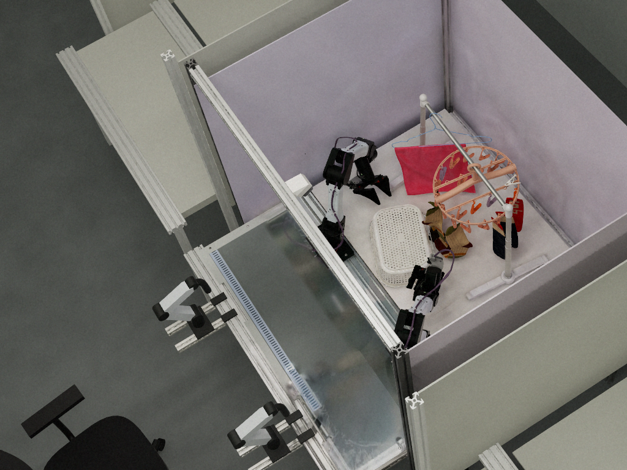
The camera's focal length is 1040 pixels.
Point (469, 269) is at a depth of 421cm.
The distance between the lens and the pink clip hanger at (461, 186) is 395cm.
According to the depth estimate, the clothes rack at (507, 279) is 413cm from the camera.
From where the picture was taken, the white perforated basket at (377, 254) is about 423cm away.
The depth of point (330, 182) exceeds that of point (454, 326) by 98cm.
